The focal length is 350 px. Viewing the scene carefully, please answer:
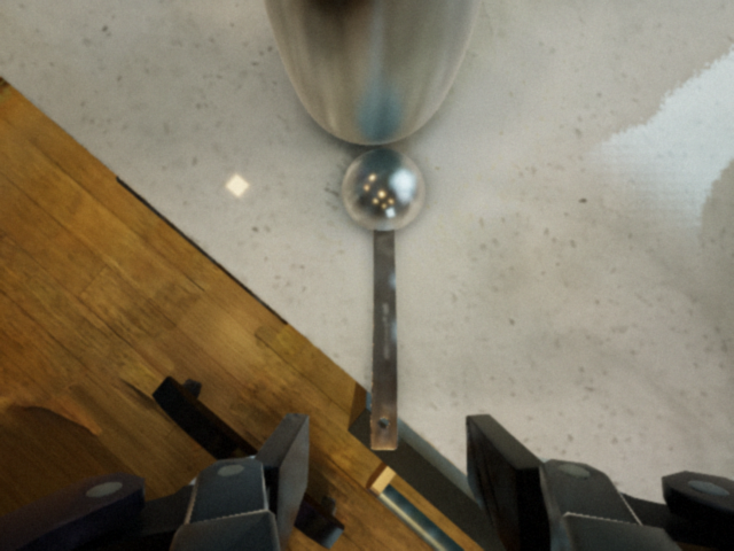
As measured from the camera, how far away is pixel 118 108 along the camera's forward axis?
190 mm

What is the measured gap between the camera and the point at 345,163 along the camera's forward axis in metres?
0.186

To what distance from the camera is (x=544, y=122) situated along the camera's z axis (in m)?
0.187

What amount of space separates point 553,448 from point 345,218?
15.6 centimetres

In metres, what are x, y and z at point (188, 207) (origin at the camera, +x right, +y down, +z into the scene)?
(-0.095, -0.036, 0.185)

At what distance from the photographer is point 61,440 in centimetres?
106.3

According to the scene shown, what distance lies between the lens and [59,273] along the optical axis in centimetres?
110.8

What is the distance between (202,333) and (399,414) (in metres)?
1.062

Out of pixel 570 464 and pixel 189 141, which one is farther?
pixel 189 141

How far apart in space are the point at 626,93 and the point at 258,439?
3.788ft

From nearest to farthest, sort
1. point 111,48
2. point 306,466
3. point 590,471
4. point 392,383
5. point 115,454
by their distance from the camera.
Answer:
point 590,471
point 306,466
point 392,383
point 111,48
point 115,454

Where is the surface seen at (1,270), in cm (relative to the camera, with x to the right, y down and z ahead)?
(-116.9, -1.7, 111.1)

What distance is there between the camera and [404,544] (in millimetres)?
1027

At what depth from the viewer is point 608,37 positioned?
191 millimetres

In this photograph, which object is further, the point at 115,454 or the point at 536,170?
the point at 115,454

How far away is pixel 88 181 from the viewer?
113.4cm

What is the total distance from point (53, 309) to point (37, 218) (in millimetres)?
302
